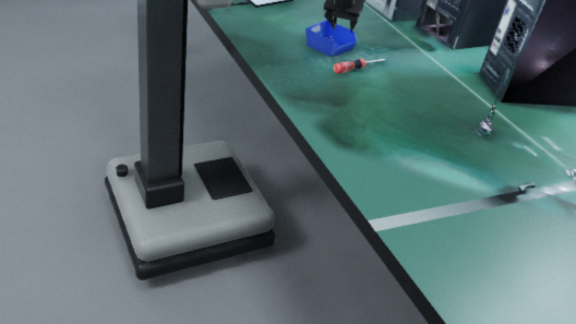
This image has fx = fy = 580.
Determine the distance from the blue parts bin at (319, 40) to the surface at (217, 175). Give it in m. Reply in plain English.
About 0.64 metres, straight-line.
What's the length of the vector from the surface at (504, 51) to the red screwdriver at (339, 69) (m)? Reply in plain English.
The distance is about 0.47 metres.
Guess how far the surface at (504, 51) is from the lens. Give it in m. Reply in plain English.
That's 1.63 metres.
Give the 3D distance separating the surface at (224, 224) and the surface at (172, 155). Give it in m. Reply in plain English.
About 0.28 metres.
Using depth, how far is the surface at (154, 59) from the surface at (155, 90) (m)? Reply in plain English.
They're about 0.10 metres apart.
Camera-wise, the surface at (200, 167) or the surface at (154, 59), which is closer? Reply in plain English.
I'd say the surface at (154, 59).
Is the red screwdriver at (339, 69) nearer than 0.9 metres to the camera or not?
no
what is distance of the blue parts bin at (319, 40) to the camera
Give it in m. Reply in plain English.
1.70 metres, roughly.
